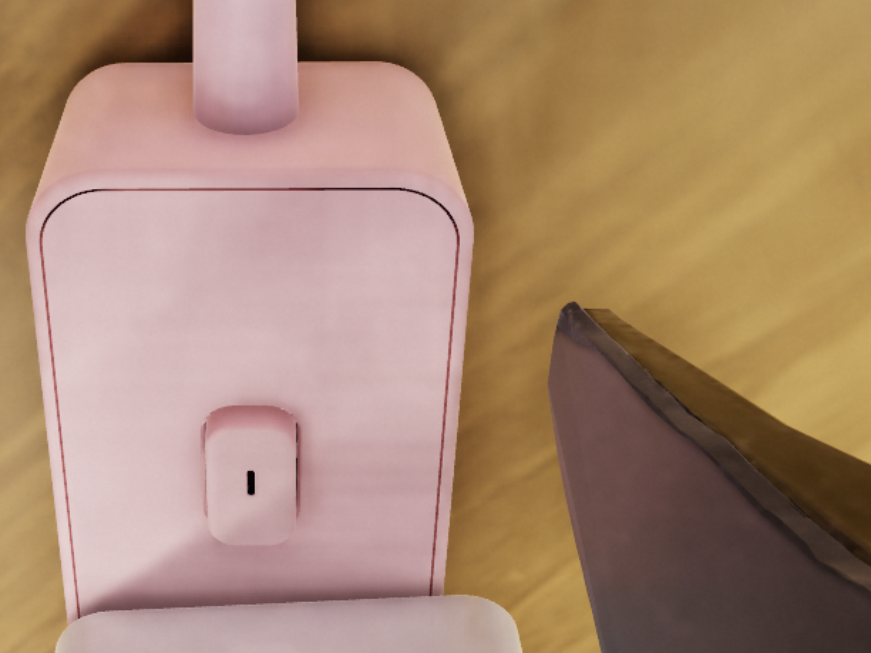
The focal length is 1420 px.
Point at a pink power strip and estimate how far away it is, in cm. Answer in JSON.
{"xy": [318, 414], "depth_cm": 15.1}
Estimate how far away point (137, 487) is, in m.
0.157
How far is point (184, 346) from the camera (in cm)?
14.7
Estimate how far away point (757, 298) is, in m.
0.176
